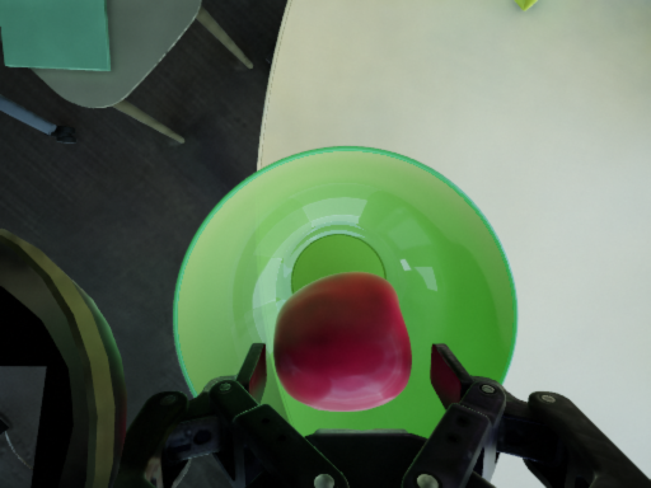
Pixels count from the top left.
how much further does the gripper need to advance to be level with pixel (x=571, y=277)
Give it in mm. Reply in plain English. Depth-wise, along the approach, pixel (x=571, y=277) lies in front of the fingers by 51 mm.
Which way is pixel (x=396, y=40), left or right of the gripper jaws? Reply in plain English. To line up with pixel (x=396, y=40), the gripper must shift right.
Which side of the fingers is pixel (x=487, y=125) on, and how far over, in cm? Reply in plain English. To be in line with pixel (x=487, y=125), the fingertips should slide 9.0 cm to the right.
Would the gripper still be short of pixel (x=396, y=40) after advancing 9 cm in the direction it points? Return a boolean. false
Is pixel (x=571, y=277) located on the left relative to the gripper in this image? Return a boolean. false
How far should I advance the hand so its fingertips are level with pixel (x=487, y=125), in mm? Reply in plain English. In the pointing direction, the distance still to close between the jaws and pixel (x=487, y=125) is 52 mm.
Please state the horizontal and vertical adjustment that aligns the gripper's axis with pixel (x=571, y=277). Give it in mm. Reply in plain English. The alignment correction needed for pixel (x=571, y=277) in the gripper's own frame is 155 mm to the right and 26 mm up.
